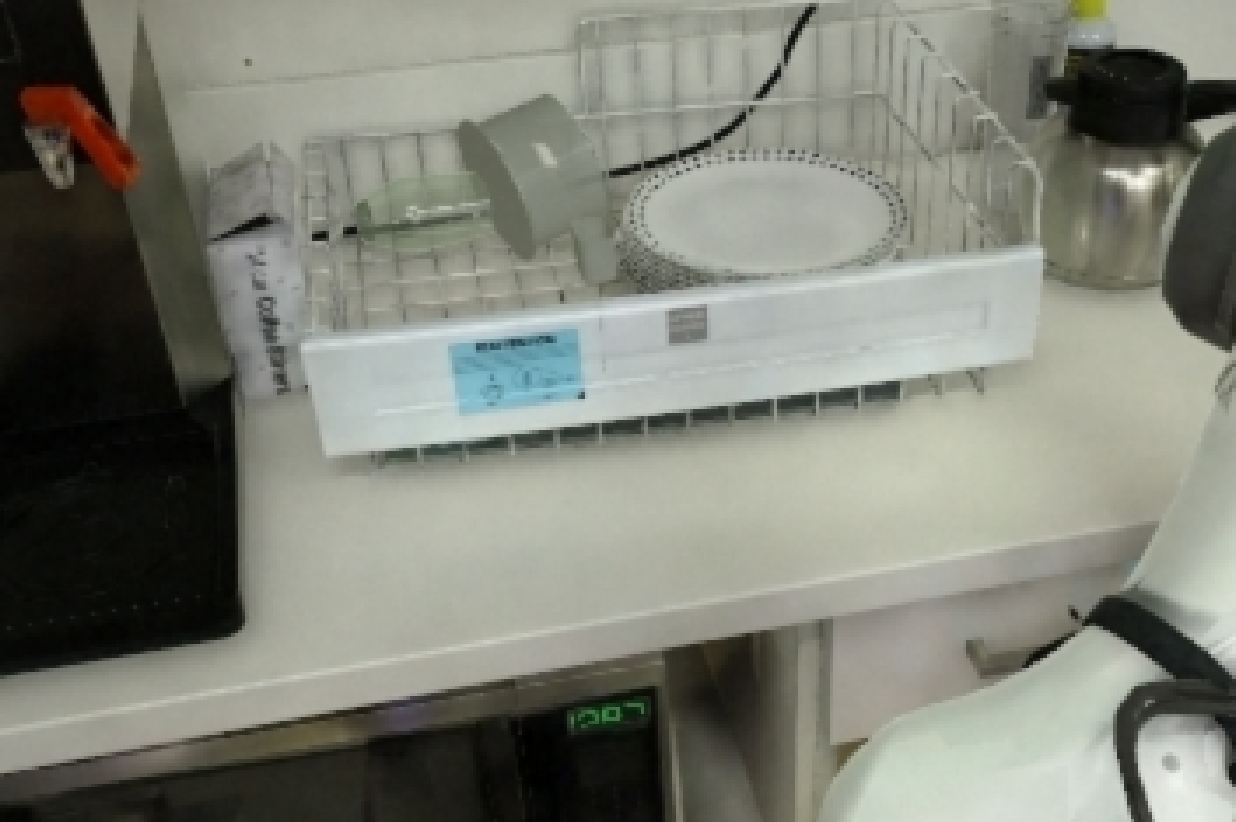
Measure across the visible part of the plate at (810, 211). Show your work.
Real size ≈ 25.9 cm
Edge pixels: (626, 213), (910, 213)
Size in pixels = 910 − 626 = 284 px
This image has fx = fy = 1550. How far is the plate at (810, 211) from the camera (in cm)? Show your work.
Depth = focal length × real size / size in pixels = 1550 × 25.9 / 284 = 141.4 cm
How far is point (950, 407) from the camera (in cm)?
126.0
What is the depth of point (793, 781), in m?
1.30
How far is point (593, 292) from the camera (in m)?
1.41
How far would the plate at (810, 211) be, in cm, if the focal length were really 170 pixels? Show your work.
Depth = focal length × real size / size in pixels = 170 × 25.9 / 284 = 15.5 cm
